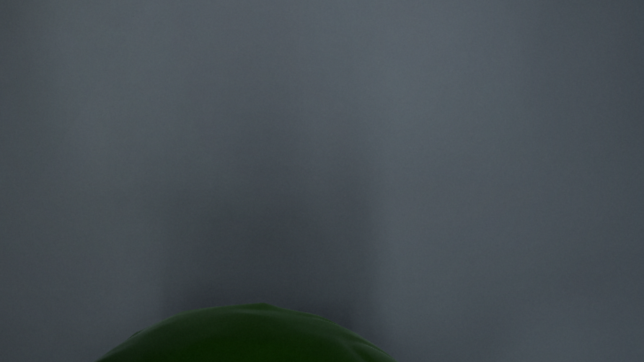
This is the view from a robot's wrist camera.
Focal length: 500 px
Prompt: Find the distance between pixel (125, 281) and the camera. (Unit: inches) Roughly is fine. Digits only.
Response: 5

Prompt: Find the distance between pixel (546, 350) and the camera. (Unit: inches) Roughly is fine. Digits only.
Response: 5

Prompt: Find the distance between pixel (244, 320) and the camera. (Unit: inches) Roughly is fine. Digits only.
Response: 3

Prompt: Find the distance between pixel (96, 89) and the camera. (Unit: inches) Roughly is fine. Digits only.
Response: 4

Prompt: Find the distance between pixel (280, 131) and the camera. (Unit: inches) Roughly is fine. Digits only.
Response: 4

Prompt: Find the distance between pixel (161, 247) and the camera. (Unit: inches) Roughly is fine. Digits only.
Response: 5

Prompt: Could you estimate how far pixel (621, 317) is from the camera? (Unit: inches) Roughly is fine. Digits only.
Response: 5

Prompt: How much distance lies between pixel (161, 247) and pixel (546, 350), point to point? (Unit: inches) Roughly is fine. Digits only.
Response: 4

